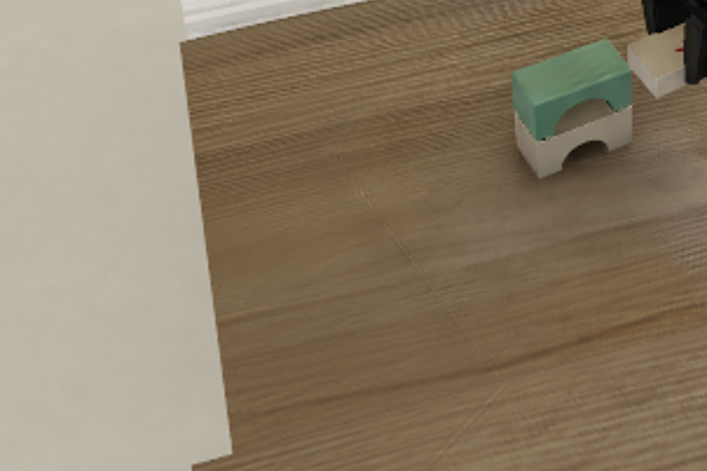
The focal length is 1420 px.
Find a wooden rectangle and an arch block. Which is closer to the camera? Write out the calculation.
Wooden rectangle: pixel (668, 73), depth ≈ 73.1 cm
Arch block: pixel (544, 153), depth ≈ 81.0 cm
Depths: 73.1 < 81.0
Closer: wooden rectangle
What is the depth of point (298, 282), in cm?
78.2
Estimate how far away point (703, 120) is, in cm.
84.6
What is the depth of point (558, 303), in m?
0.758
